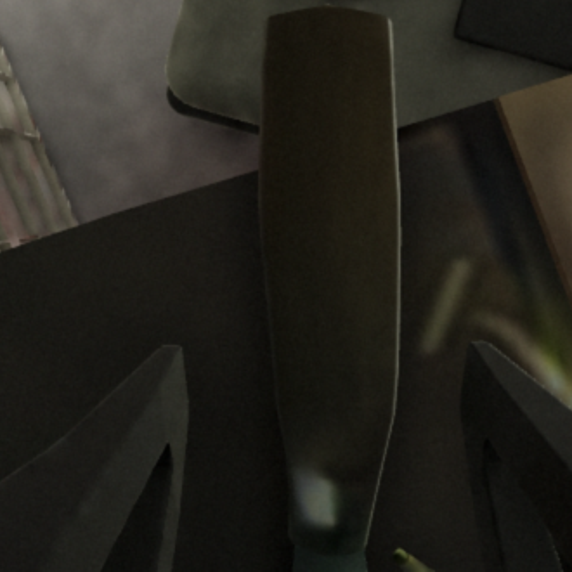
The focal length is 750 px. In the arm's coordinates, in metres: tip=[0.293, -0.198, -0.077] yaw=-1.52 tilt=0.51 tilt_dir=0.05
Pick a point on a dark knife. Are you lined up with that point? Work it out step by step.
Dark knife: pixel (325, 295)
Going straight down, the gripper lands at: (322, 354)
Gap right in the image ≈ 0.001 m
Gap up in the image ≈ 0.010 m
Image right, in the arm's axes = (cos(yaw), sin(yaw)) = (cos(-1.52), sin(-1.52)) = (0.051, -0.999)
Image up, in the arm's axes = (-sin(yaw), cos(yaw)) = (0.999, 0.051)
Move = gap right × image right + gap up × image up = 0.001 × (0.051, -0.999) + 0.010 × (0.999, 0.051) = (0.010, 0.000) m
Goal = tip + move = (0.293, -0.198) + (0.010, 0.000) = (0.303, -0.198) m
Length of the move = √(0.010² + 0.000²) = 0.010 m
Lined up (within 0.02 m)? 0.010 < 0.02, so yes
